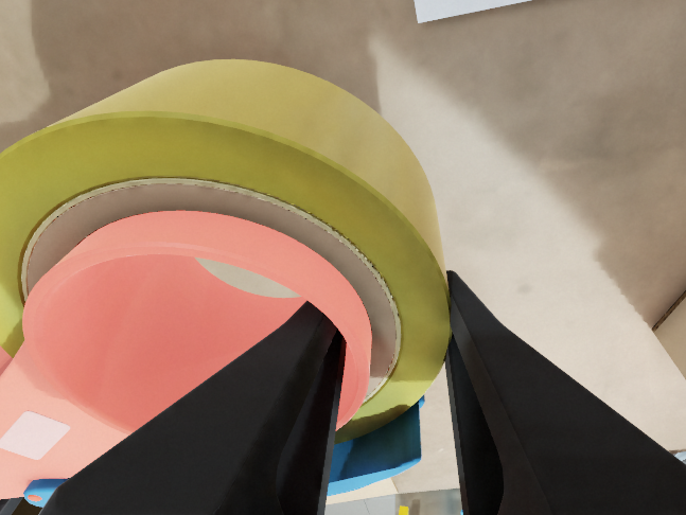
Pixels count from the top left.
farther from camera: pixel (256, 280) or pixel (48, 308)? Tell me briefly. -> Pixel (256, 280).
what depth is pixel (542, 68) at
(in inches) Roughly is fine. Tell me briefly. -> Roughly 6 inches from the viewpoint.
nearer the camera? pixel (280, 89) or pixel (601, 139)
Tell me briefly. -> Should be pixel (280, 89).
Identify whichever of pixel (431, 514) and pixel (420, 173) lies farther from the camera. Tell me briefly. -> Pixel (431, 514), it's more distant.
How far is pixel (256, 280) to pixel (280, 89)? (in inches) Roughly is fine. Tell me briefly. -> Straight line: 7 inches.
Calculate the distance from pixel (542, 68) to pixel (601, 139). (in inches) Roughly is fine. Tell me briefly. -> My estimate is 2 inches.
